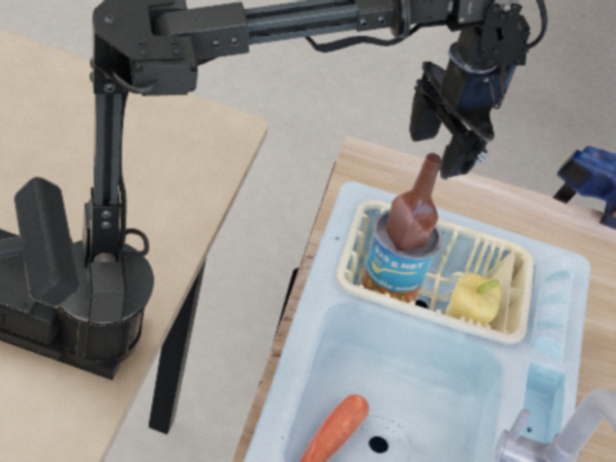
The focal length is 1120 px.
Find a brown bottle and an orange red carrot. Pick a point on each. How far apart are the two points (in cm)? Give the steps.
Brown bottle: pixel (410, 205), depth ≈ 102.1 cm
Orange red carrot: pixel (339, 431), depth ≈ 98.6 cm
Offset in the image plane ≈ 21.2 cm
Depth offset = 102.1 - 98.6 = 3.5 cm
Straight-line distance = √(offset in the image plane² + depth offset²) = √(21.2² + 3.5²) = 21.5 cm
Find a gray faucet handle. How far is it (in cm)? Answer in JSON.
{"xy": [499, 447], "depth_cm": 90.6}
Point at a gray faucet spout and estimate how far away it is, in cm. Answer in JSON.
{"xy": [594, 402], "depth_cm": 82.3}
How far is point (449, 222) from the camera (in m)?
1.123
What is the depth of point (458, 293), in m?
1.045
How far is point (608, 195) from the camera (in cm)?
125.7
